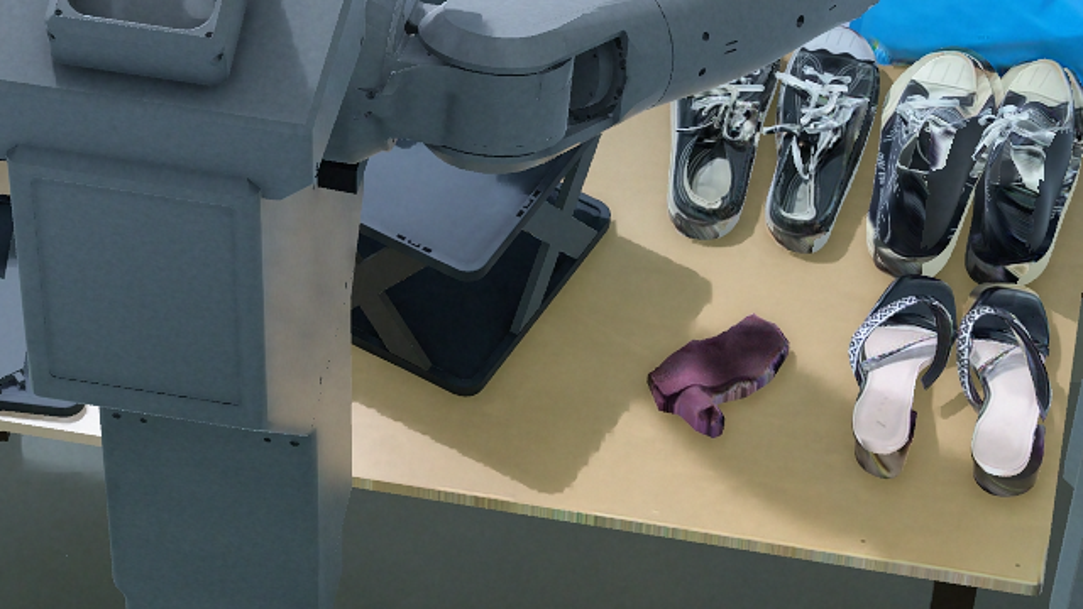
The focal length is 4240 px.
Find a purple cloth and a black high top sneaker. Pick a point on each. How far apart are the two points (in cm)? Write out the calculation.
Purple cloth: pixel (692, 366), depth ≈ 390.6 cm
Black high top sneaker: pixel (919, 175), depth ≈ 391.2 cm
Difference across the image ≈ 27.4 cm
Depth difference = 391.2 - 390.6 = 0.6 cm
Distance = sqrt(difference across the image^2 + depth difference^2) = sqrt(27.4^2 + 0.6^2) = 27.4 cm
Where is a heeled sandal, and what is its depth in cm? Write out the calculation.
Location: (1016, 386)
Edges: (963, 390), (1050, 388)
Size in the image = sqrt((1050 - 963)^2 + (390 - 388)^2) = 87 px
Physical size ≈ 8.0 cm
Depth = focal length * physical size / size in the image = 4240 * 8.0 / 87 = 389.9 cm
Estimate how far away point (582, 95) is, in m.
3.279
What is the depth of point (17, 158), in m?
3.016
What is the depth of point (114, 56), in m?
2.959
